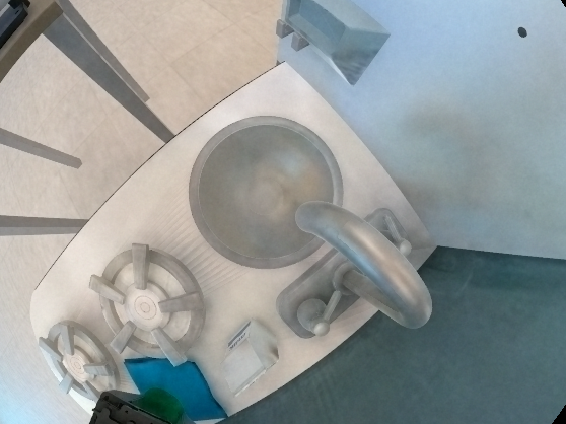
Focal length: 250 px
Which has more distance from the camera: the milk carton at pixel (254, 354) or the tap handle at pixel (317, 311)? -> the tap handle
Which has more distance from the camera: the spot at (422, 197) or the spout at pixel (382, 263)? -> the spot at (422, 197)
Which has more distance from the camera: the spot at (356, 37) or the sink bowl at pixel (260, 194)? -> the sink bowl at pixel (260, 194)
Which has more distance from the camera: the spot at (192, 352) or the spot at (319, 405)? -> the spot at (192, 352)
Which has more distance from the camera: the spot at (427, 294) or the spot at (344, 62)? -> the spot at (344, 62)
Give me the depth of the spot at (516, 270). -> 153 millimeters
The milk carton at pixel (254, 354) from the spout at pixel (382, 263), distance? -> 139 millimeters
